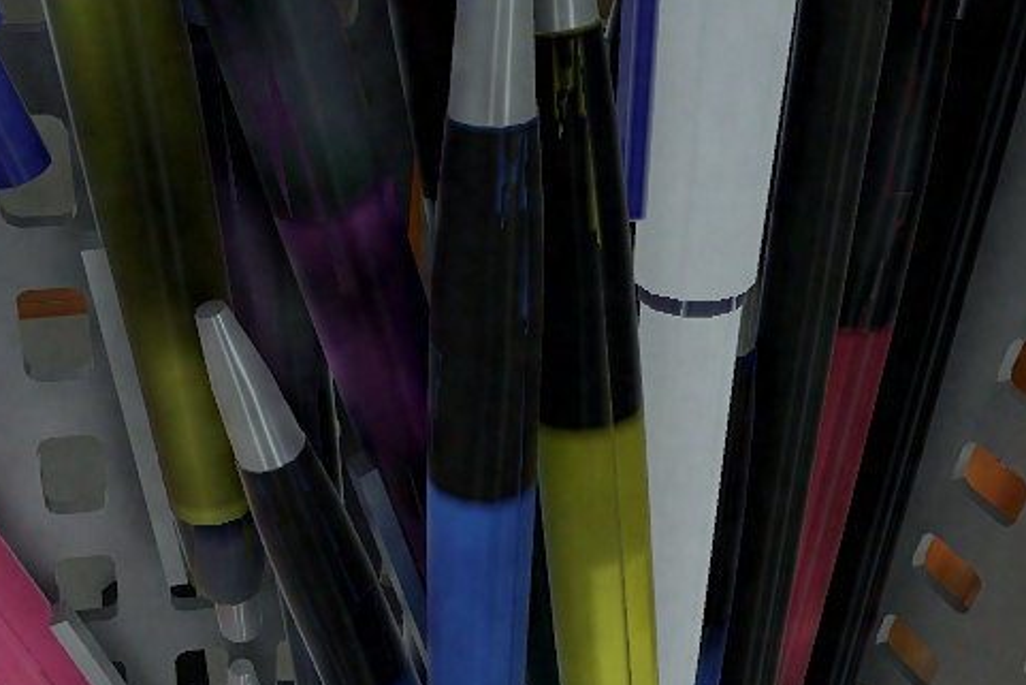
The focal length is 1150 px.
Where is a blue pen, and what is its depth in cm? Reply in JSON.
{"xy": [261, 415], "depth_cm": 11.1}
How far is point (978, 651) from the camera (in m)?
0.143
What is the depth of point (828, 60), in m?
0.109
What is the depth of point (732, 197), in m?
0.103
